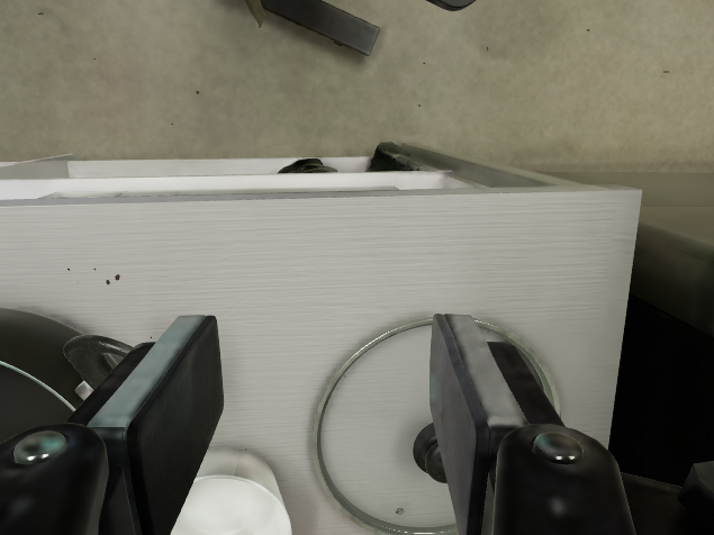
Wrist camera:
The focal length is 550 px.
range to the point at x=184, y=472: 3 inches
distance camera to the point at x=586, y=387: 22 inches
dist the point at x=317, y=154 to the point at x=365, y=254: 37 inches
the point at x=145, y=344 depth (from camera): 4 inches
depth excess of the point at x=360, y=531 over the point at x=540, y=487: 20 inches
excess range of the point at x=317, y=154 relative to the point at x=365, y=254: 35 inches
